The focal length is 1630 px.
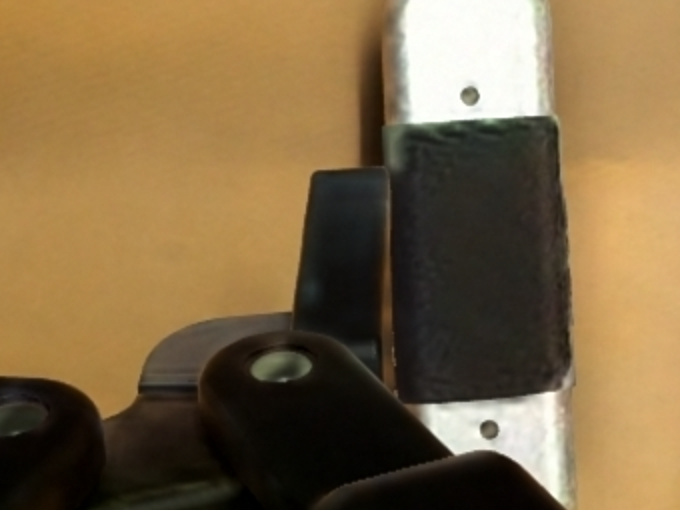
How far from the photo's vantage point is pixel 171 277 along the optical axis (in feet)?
0.800

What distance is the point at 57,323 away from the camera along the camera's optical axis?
0.805 feet

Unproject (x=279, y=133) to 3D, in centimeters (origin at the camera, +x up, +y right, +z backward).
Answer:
(1.8, -0.9, -24.2)

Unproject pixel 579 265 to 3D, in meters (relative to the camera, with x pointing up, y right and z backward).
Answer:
(-0.001, 0.035, -0.240)

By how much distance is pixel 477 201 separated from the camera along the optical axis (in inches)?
8.50

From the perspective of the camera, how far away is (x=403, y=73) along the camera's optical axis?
0.217 meters

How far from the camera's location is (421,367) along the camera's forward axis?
0.715ft

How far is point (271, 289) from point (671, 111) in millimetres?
65

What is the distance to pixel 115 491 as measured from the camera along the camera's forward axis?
0.113m

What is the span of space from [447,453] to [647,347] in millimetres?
141

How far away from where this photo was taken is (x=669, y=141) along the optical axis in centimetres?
23.8

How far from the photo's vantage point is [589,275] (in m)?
0.240

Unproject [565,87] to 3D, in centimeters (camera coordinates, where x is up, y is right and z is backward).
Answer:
(2.5, 3.3, -23.9)

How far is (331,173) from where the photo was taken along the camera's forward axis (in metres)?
0.156
